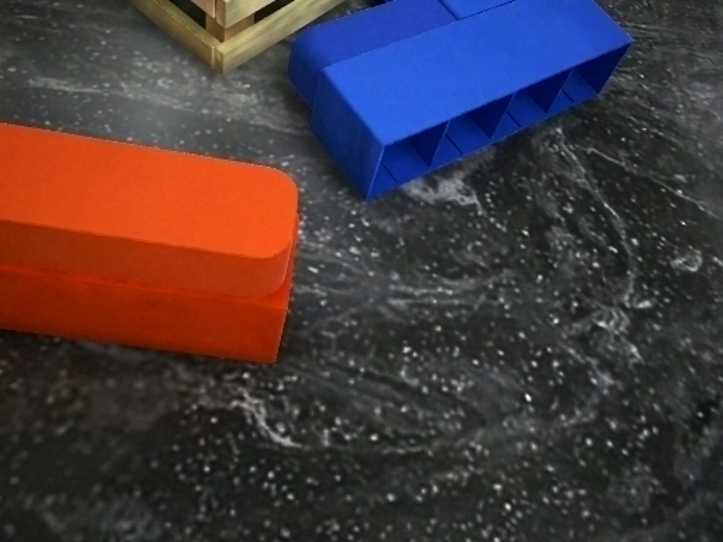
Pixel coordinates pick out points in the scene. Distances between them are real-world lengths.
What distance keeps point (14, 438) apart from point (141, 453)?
3.4cm

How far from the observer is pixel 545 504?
0.215m

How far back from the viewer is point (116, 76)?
0.266 m

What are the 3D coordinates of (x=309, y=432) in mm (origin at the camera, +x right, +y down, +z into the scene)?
(-15, 48, 212)

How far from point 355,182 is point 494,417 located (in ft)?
0.313

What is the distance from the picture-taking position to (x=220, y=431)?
8.16 inches

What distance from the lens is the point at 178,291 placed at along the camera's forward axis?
185mm

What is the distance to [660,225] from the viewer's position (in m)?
0.281

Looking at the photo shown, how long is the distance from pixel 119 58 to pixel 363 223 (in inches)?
4.49

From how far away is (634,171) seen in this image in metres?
0.293

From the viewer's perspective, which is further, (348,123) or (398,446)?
(348,123)

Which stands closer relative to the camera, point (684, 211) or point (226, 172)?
point (226, 172)

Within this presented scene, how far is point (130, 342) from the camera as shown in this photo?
0.212m

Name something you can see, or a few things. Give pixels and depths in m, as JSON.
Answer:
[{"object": "red-orange toy brick", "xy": [161, 260], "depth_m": 0.174}, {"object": "blue toy brick", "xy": [413, 85], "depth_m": 0.248}]

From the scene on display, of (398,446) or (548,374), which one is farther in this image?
(548,374)

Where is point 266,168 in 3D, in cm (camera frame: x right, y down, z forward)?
(-2.5, -2.7, 18.4)

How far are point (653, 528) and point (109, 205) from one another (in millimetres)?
182

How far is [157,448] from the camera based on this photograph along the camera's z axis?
0.201 meters
